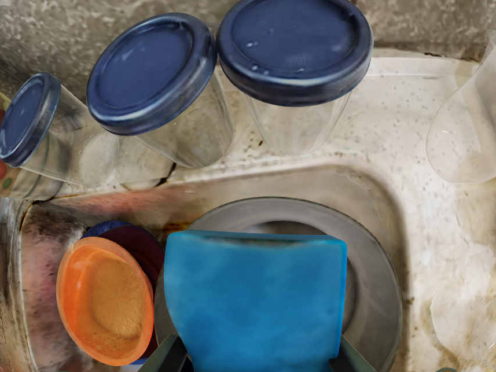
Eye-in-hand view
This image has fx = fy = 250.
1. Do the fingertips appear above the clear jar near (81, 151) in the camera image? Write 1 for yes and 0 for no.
0.
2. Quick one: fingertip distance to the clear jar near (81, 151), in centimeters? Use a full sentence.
Measured from the fingertips, the clear jar near (81, 151) is 19.6 centimeters away.
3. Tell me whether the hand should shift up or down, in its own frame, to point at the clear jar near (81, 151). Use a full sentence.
In the end effector's frame, pointing straight at the clear jar near (81, 151) requires the gripper to move up.
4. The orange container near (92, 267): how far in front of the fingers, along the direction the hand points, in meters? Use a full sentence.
Measured along the approach axis, the fingertips are short of the orange container near (92, 267) by 0.183 meters.
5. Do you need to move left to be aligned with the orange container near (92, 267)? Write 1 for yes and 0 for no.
1
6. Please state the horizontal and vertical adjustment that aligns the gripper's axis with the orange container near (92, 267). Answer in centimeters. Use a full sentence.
Aligning the claw with the orange container near (92, 267) in the gripper's own frame takes 22.7 centimeters to the left and 2.2 centimeters down.
